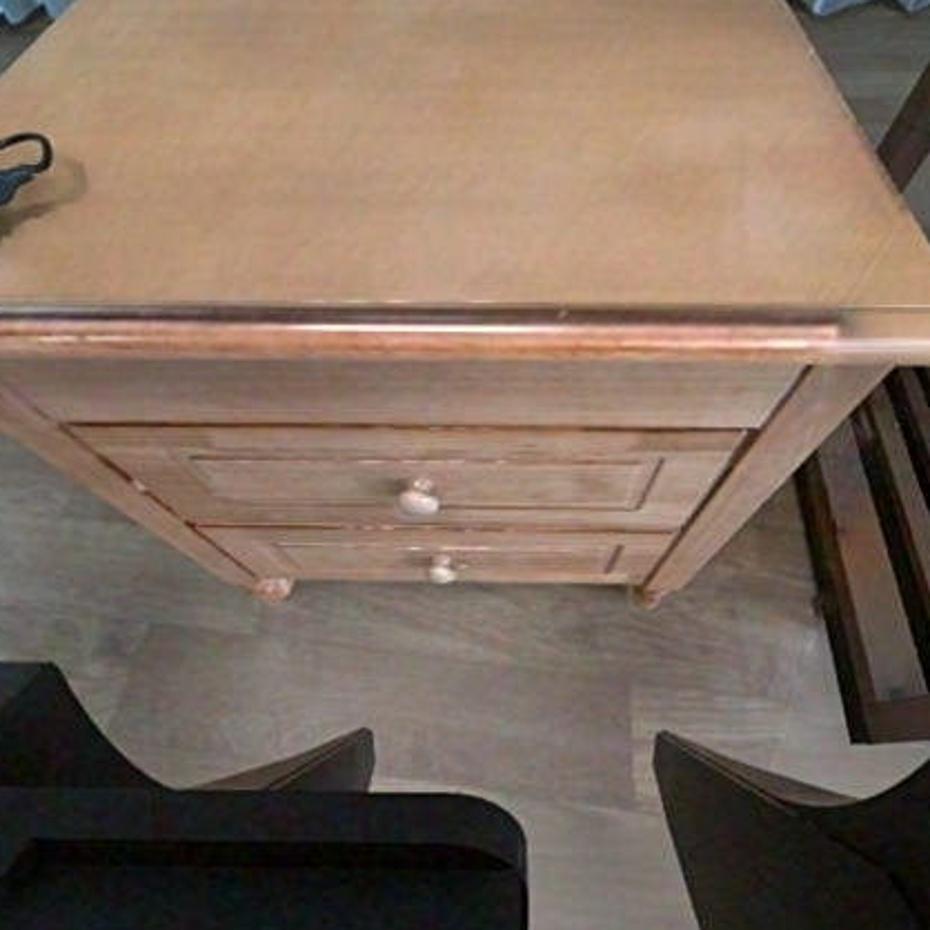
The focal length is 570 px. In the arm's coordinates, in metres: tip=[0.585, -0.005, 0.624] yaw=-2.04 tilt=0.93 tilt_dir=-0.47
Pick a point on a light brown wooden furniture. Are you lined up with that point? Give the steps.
Light brown wooden furniture: at (323, 461)
Going straight down, the gripper lands at: (508, 764)
Gap right in the picture ≈ -0.118 m
Gap up in the picture ≈ 0.154 m
Picture right, in the arm's axes = (cos(yaw), sin(yaw)) = (cos(-2.04), sin(-2.04)) = (-0.452, -0.892)
Picture up, in the arm's axes = (-sin(yaw), cos(yaw)) = (0.892, -0.452)
Move = gap right · picture right + gap up · picture up = -0.118 · (-0.452, -0.892) + 0.154 · (0.892, -0.452) = (0.191, 0.036) m
Target = tip + move = (0.585, -0.005) + (0.191, 0.036) = (0.776, 0.031) m
Length of the move = √(0.191² + 0.036²) = 0.194 m
Lined up (within 0.02 m)? 0.194 ≥ 0.02, so no
